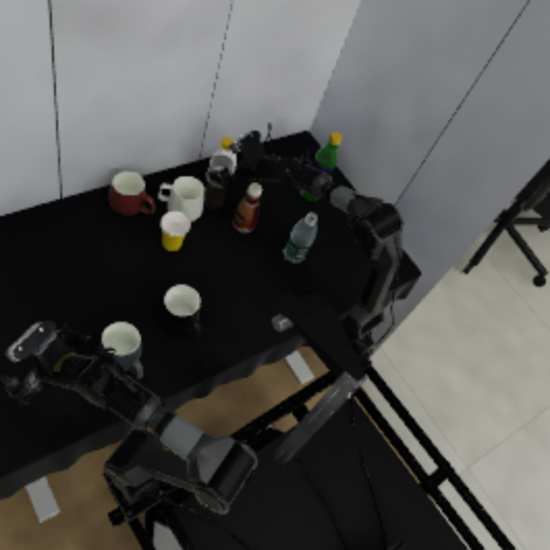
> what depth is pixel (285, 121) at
1.79 m
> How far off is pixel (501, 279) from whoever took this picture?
2.79 m
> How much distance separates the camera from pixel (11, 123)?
1.23 m
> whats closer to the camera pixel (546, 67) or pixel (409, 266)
pixel (546, 67)
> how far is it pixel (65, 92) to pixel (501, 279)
2.19 m
